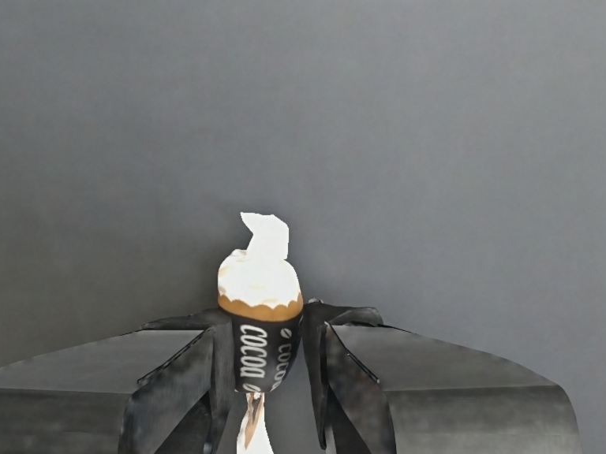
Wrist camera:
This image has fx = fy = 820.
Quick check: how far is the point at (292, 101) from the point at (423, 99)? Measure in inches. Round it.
1 inch.
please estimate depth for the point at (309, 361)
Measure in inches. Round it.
6 inches.
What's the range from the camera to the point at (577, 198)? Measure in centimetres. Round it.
17 centimetres.
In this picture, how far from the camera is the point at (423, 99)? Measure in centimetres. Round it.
16 centimetres.
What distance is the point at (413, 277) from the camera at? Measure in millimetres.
176 millimetres.
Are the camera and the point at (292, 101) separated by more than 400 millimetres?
No.
